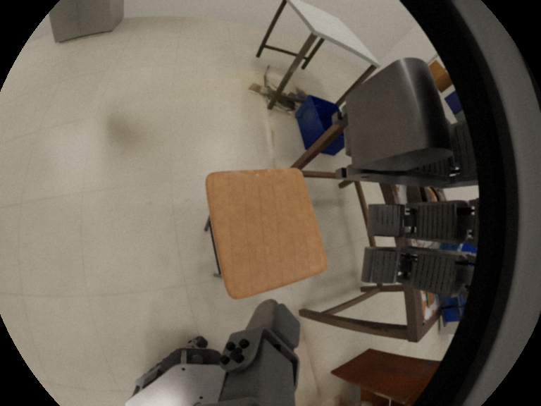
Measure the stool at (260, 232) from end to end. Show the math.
True size ≈ 34.9 cm
Edges: (245, 169), (275, 288)
Apparent size = √((275 - 245)² + (288 - 169)²) = 123 px
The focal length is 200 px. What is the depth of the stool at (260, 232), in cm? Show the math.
Distance from the camera = focal length · true size / apparent size = 200 · 34.9 / 123 = 56.7 cm
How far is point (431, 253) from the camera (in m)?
0.090
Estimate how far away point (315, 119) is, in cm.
142.1
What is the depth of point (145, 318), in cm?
79.3
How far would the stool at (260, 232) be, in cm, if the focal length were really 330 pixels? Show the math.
Distance from the camera = focal length · true size / apparent size = 330 · 34.9 / 123 = 93.6 cm
